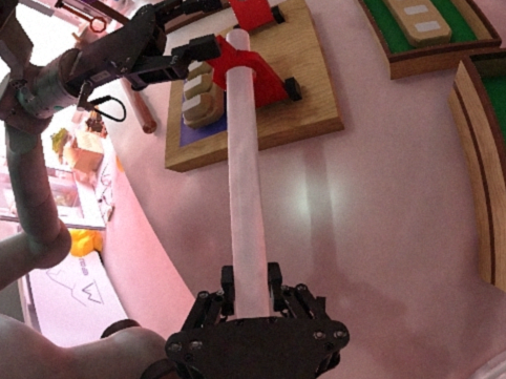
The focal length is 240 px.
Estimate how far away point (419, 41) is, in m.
0.180
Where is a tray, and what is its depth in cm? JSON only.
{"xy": [473, 170], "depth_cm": 14.6}
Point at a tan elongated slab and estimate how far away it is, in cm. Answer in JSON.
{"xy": [419, 13], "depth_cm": 17.8}
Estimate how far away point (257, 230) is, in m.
0.156
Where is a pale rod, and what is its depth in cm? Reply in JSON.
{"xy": [239, 132], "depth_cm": 17.0}
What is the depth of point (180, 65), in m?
0.145
